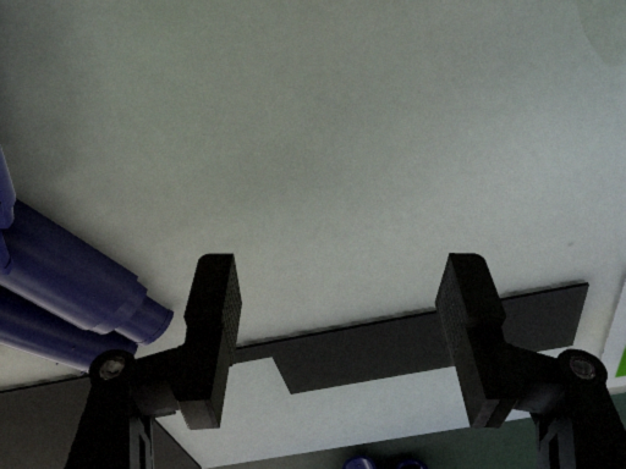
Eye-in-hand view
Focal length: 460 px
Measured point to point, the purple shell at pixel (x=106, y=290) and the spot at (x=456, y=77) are 16.1 cm apart.
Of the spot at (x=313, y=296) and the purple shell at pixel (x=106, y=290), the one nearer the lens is the purple shell at pixel (x=106, y=290).
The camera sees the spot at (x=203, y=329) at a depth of 9.2 cm.
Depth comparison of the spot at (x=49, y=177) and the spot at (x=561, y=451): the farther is the spot at (x=49, y=177).
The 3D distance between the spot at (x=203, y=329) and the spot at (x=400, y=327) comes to 16.5 cm.
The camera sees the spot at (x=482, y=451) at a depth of 36.6 cm.
